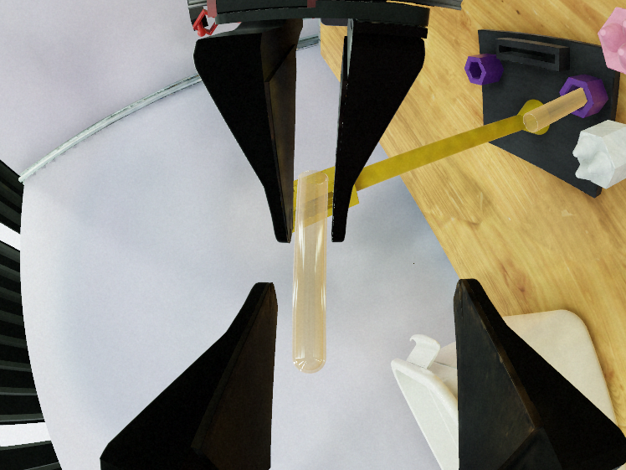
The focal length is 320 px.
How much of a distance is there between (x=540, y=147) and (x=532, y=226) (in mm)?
102

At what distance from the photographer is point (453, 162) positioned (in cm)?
39.7

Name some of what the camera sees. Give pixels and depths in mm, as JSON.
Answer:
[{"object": "test tube", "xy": [302, 312], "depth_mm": 109}, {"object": "white tulip", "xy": [613, 159], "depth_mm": 67}]

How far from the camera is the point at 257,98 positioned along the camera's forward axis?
3.42 inches

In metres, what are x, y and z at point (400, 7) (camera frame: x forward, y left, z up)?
(0.068, -0.021, 0.059)

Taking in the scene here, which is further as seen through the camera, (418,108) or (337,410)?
(337,410)

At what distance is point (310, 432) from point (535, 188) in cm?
47.2

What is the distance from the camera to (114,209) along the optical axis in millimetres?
623

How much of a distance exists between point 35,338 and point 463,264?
0.91m

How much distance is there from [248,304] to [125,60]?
2.572 ft

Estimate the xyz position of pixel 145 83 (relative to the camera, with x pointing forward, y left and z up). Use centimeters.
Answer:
(68.2, 43.4, 37.0)

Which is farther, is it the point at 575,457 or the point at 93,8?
the point at 93,8

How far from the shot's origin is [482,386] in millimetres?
78

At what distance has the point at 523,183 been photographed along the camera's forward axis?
280 millimetres

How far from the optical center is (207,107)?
0.70m

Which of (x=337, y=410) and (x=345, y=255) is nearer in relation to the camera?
(x=337, y=410)

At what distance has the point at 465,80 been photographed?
299 millimetres

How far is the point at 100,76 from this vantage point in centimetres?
59.7
